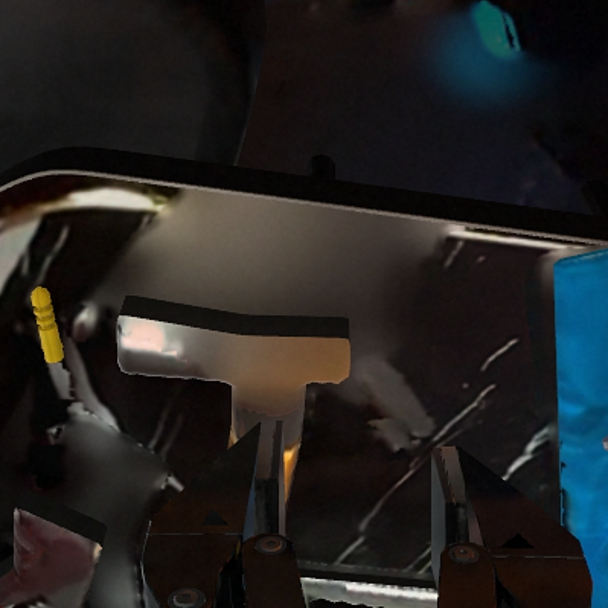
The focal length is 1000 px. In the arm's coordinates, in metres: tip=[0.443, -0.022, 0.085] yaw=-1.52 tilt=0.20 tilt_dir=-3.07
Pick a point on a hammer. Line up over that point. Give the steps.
Hammer: pixel (232, 348)
Where the gripper would land: (349, 267)
Offset right in the image ~ -0.031 m
Offset up in the image ~ -0.016 m
Image right, in the arm's axes = (cos(yaw), sin(yaw)) = (cos(-1.52), sin(-1.52)) = (0.051, -0.999)
Image up, in the arm's axes = (-sin(yaw), cos(yaw)) = (0.999, 0.051)
Move = offset right * image right + offset up * image up = -0.031 * (0.051, -0.999) + (-0.016) * (0.999, 0.051) = (-0.018, 0.030) m
New position = tip + move = (0.443, -0.022) + (-0.018, 0.030) = (0.425, 0.008) m
Length of the move = sqrt((-0.018)**2 + 0.030**2) = 0.035 m
Lined up to begin with (within 0.02 m)? 0.035 >= 0.02, so no
